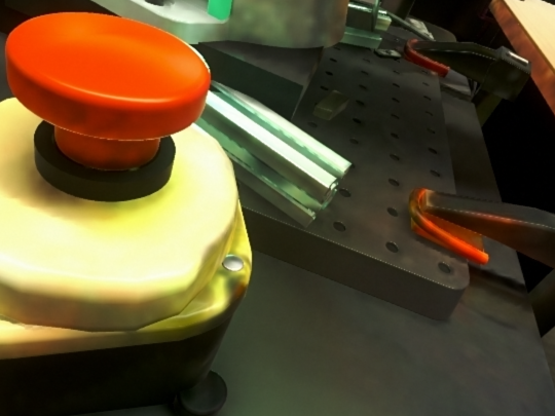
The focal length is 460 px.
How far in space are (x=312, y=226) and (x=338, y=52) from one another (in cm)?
20.3

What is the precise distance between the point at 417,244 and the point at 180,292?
14.3 cm

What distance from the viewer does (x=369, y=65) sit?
13.99 inches

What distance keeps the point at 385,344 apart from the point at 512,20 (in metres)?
0.655

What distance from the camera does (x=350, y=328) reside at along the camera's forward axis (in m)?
0.188

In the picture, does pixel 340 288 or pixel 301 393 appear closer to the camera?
pixel 301 393

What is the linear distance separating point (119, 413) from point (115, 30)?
0.108m

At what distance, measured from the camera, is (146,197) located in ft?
0.356

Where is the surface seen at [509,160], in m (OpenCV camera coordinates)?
(0.555, -0.114, 1.101)

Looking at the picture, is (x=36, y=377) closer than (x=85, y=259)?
No

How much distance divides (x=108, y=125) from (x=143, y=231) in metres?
0.026

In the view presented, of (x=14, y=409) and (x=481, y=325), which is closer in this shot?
(x=14, y=409)

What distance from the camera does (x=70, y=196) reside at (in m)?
0.102

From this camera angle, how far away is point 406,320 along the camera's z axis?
199 mm

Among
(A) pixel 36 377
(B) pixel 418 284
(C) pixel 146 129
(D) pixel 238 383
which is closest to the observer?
(C) pixel 146 129

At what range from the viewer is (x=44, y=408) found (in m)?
0.126

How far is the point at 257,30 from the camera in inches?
8.47

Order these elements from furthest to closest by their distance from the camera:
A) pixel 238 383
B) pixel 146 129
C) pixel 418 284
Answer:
pixel 418 284
pixel 238 383
pixel 146 129

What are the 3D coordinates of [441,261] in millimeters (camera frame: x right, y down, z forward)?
(74, 24, 210)

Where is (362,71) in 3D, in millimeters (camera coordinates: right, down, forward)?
(64, -103, 344)

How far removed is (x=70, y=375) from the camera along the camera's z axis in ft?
0.385

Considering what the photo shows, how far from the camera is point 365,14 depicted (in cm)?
33.3

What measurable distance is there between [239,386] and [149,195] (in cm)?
8.0
